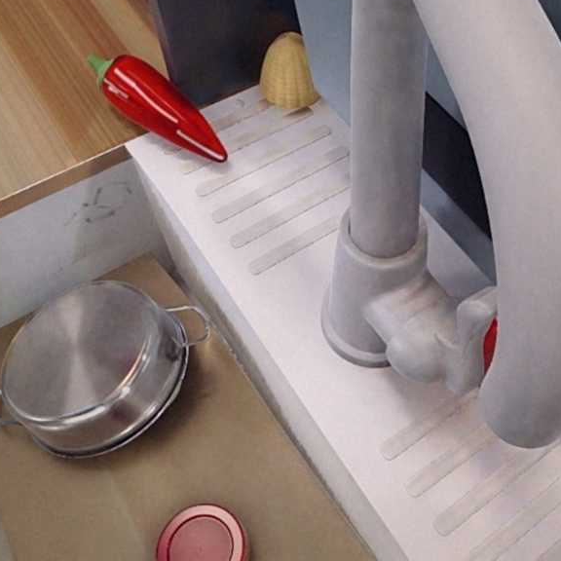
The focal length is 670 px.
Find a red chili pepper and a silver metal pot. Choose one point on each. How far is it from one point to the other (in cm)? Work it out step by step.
Red chili pepper: at (145, 101), depth ≈ 35.0 cm
Silver metal pot: at (109, 391), depth ≈ 33.9 cm
Difference across the image ≈ 14.9 cm
Depth difference = 35.0 - 33.9 = 1.1 cm
Total distance = √(difference across the image² + depth difference²) = √(14.9² + 1.1²) = 14.9 cm
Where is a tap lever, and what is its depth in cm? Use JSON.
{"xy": [446, 342], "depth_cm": 24.2}
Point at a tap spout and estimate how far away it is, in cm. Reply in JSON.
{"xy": [529, 138], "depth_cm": 9.1}
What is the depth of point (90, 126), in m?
0.371
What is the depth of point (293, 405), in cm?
33.2
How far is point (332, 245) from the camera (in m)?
0.337
